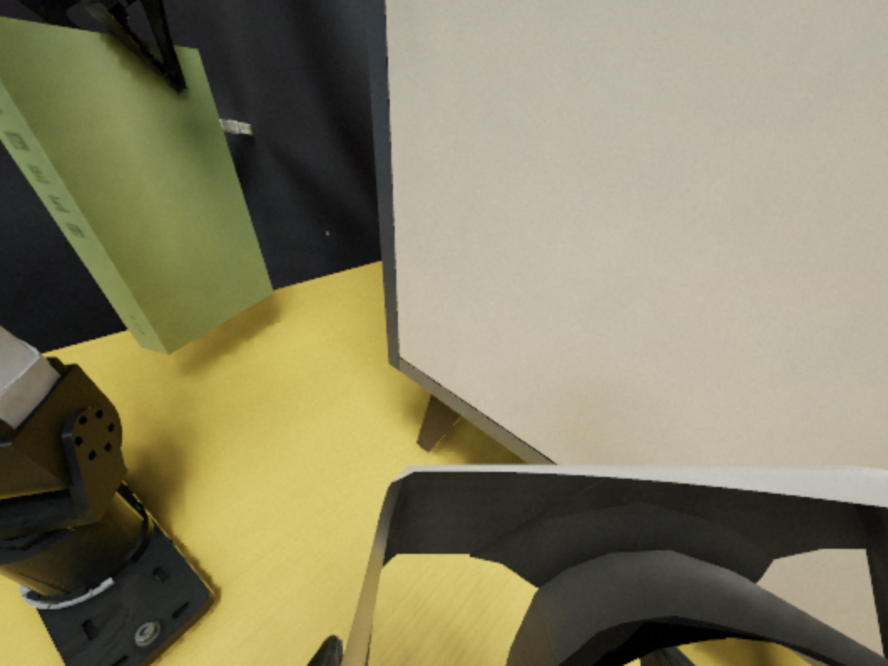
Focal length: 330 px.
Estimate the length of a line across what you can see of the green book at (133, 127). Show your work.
Physical size ≈ 19.1 cm
Edge pixels: (37, 193), (207, 78)
Size in the image = √((207 − 37)² + (193 − 78)²) = 205 px
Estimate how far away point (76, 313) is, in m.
0.87
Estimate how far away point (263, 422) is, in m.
0.39
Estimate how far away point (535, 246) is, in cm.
15.5
